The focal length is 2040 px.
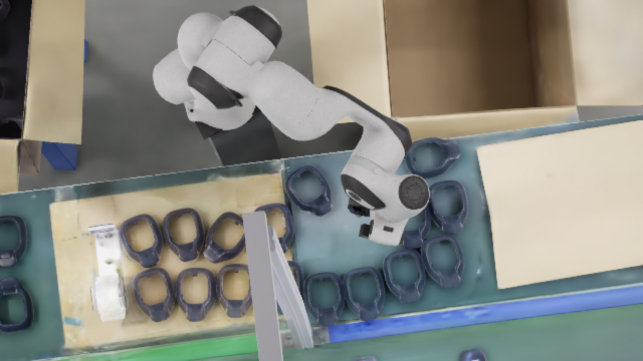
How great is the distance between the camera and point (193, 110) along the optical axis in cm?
461.9

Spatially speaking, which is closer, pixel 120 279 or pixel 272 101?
pixel 272 101

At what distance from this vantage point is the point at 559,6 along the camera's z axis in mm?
4730

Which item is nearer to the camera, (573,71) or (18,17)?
(573,71)

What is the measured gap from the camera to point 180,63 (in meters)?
4.247

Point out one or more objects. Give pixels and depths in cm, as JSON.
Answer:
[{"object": "dark blue housing", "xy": [417, 237], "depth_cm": 451.1}, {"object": "dark navy ring housing", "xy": [203, 308], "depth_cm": 449.8}, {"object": "beige cardboard sheet", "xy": [556, 229], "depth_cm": 451.8}]

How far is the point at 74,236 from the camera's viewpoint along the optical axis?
457.7 cm

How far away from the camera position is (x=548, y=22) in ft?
15.919

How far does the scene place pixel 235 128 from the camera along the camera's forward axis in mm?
4615

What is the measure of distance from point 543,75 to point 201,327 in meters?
1.073

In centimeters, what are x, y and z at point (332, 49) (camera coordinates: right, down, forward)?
(2.4, -29.7, 463.0)

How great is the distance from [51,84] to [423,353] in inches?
41.04

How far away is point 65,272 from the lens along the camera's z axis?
4.560 meters

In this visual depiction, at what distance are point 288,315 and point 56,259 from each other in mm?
786

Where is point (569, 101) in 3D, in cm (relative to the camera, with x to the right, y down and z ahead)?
(56.8, -18.1, 468.4)

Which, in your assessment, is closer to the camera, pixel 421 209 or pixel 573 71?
pixel 421 209

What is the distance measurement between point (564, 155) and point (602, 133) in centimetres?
9.9

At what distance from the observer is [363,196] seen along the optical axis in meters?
4.124
